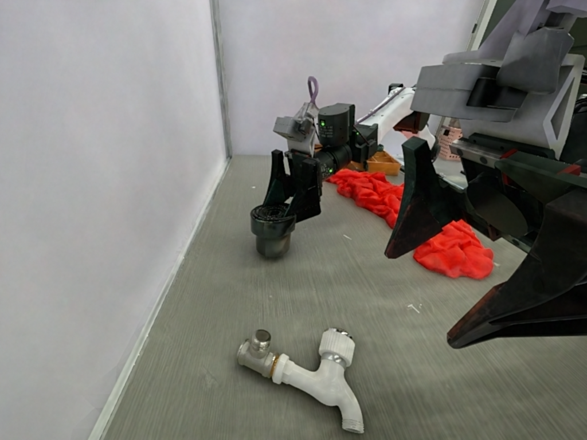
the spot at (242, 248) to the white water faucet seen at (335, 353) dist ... 26.2 centimetres.
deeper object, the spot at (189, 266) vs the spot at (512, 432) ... The spot at (189, 266).
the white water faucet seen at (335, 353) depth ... 23.6 centimetres.
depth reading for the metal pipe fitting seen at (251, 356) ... 23.6 centimetres.
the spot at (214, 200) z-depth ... 60.6 centimetres.
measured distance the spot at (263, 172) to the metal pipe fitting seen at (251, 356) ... 67.8 centimetres.
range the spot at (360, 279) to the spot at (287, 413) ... 22.1 centimetres.
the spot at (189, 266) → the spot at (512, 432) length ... 45.4 centimetres.
